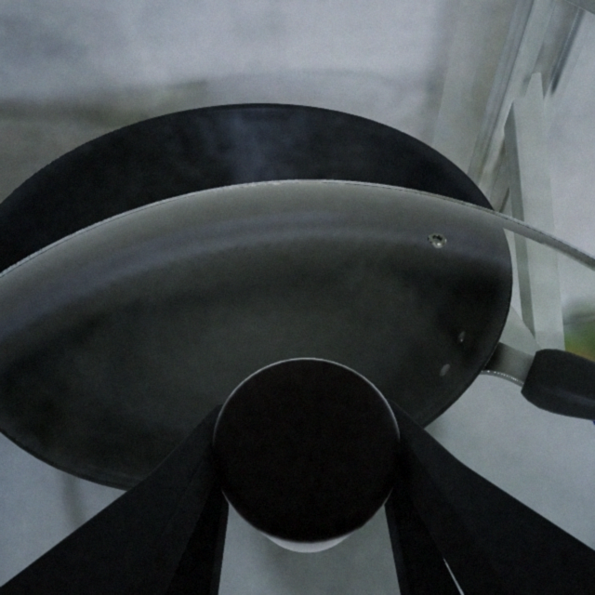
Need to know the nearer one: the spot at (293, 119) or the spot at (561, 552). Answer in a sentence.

Between the spot at (293, 119) and the spot at (561, 552), the one more in the foreground is the spot at (561, 552).

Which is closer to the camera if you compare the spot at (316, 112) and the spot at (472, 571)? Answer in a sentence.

Measured from the camera, the closer of the spot at (316, 112) and the spot at (472, 571) is the spot at (472, 571).

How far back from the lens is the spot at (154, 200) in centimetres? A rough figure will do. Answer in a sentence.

The estimated depth of the spot at (154, 200) from the camera is 39 cm.

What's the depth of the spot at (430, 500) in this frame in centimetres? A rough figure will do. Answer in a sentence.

In camera coordinates, the spot at (430, 500) has a depth of 7 cm.

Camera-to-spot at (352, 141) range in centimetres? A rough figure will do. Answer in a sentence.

Measured from the camera, the spot at (352, 141) is 38 cm away.

